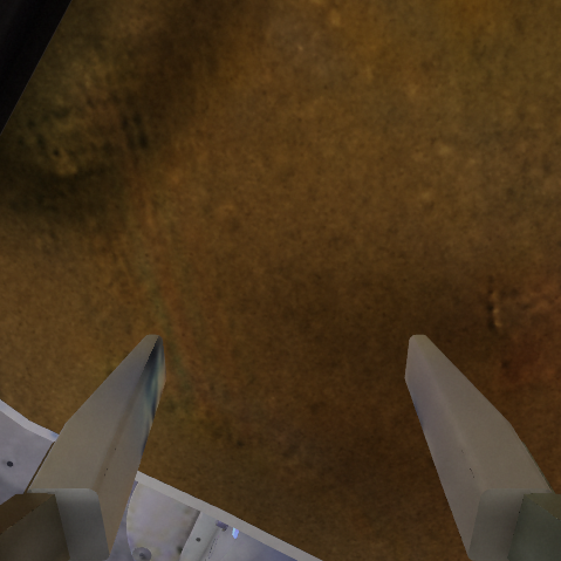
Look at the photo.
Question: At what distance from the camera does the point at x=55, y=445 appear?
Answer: roughly 111 mm

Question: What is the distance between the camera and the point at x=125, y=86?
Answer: roughly 317 mm

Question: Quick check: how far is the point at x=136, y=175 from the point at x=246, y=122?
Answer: roughly 78 mm

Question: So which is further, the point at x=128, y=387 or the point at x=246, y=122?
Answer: the point at x=246, y=122

